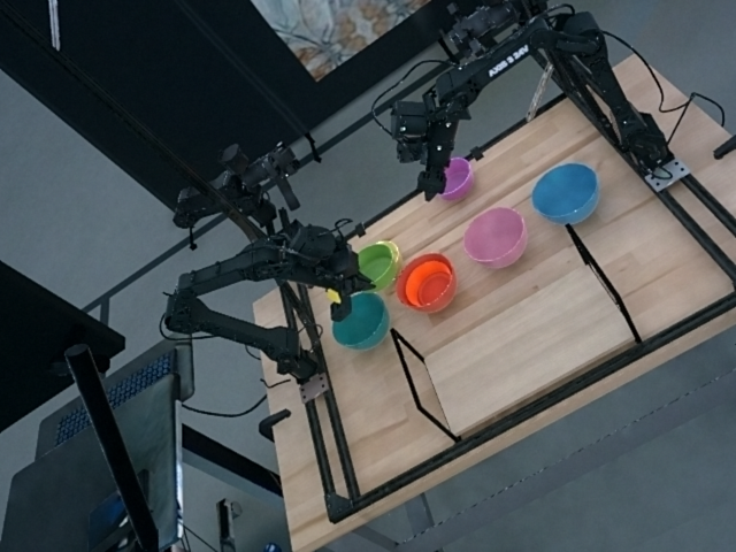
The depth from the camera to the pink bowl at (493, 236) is 5.3 ft.
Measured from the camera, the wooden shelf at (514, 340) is 4.6 ft away.
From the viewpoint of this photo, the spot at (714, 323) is 4.1 ft away.
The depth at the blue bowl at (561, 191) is 5.2 ft.
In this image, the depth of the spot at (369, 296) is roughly 5.5 ft.
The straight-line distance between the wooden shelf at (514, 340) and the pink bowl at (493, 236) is 1.0 ft.
